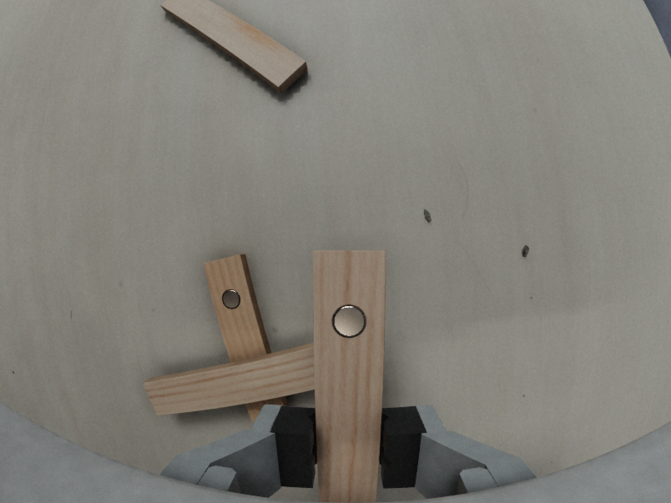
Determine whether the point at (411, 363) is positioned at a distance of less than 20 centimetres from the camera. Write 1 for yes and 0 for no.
1
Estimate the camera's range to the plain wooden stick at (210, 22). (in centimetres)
approx. 12.6 centimetres
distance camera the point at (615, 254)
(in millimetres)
approx. 126 millimetres
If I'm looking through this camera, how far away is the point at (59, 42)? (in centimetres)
approx. 13.8 centimetres
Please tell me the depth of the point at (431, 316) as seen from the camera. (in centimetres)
approx. 13.1 centimetres
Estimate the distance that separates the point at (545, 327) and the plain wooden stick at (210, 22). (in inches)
approx. 8.9 inches
